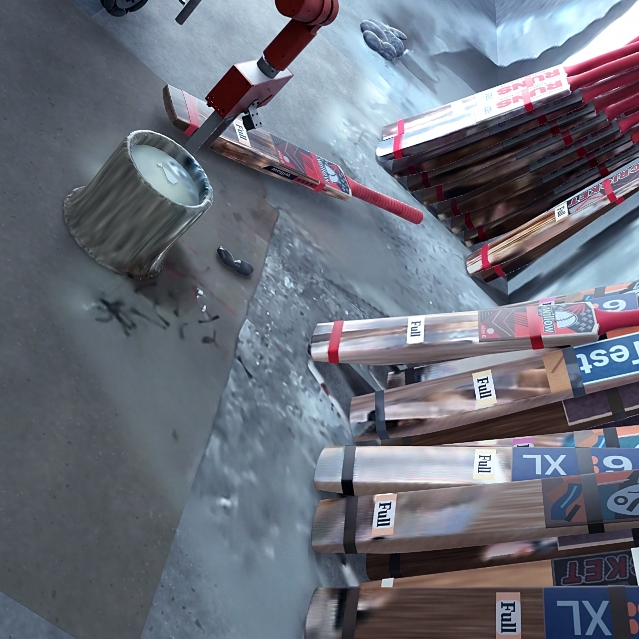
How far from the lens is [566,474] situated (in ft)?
4.644

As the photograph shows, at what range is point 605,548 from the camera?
4.400 ft

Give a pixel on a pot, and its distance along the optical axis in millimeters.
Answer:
[109, 226], 1450 millimeters

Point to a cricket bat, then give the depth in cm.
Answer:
[255, 155], 197.8 cm

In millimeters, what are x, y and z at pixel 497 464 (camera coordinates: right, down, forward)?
(301, 244, 1464)

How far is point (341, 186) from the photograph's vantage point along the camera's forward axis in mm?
2185

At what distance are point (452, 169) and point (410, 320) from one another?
96.6 centimetres

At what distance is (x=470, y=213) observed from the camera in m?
2.684

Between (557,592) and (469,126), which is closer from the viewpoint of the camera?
(557,592)

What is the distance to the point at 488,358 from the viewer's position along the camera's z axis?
1.786 metres

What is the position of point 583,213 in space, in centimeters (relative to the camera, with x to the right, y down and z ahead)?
(73.5, -29.5, 241.4)

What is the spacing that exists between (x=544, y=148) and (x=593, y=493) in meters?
1.423

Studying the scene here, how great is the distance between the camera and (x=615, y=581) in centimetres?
126.4

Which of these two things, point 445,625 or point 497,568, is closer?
point 445,625

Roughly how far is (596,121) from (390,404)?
124.4 centimetres

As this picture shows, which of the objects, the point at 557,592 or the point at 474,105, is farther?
the point at 474,105

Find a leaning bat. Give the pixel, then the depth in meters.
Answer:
(413, 345), 1.687 meters

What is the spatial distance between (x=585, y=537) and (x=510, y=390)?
1.108ft

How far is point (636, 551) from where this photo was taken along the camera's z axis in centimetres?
129.4

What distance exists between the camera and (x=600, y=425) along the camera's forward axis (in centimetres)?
163.6
